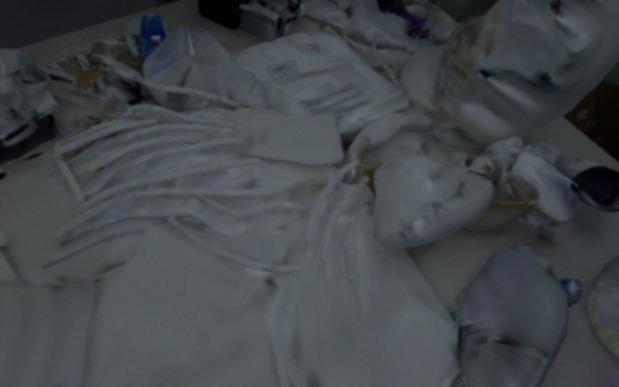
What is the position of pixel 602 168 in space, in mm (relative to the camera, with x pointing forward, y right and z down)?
(1254, 744, -63)

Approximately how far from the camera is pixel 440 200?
3.314 ft

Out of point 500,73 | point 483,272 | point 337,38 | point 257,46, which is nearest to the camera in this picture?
point 483,272

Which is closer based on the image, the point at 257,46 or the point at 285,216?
the point at 285,216

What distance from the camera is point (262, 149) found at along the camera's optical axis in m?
1.193

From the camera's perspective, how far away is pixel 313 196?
1153mm

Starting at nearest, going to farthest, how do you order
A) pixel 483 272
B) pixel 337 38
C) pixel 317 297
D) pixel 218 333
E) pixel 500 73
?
1. pixel 218 333
2. pixel 317 297
3. pixel 483 272
4. pixel 500 73
5. pixel 337 38

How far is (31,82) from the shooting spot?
1.102 metres

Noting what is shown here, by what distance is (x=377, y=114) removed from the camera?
142.7cm

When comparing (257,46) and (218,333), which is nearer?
(218,333)

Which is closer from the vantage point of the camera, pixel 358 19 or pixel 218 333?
pixel 218 333

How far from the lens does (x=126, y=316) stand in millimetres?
919

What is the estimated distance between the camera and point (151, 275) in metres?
0.976

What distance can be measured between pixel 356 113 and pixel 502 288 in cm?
64.6

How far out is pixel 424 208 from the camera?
102.3cm

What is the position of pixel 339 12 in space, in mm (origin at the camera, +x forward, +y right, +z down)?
(1687, 102, -619)

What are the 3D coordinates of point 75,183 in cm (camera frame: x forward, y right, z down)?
(108.0, -52.3, -2.2)

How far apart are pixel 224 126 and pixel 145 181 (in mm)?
248

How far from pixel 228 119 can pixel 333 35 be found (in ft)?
1.934

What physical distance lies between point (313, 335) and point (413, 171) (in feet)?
1.371

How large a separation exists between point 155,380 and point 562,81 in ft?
3.446

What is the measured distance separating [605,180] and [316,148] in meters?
0.731

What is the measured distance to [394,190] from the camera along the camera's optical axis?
3.598 feet
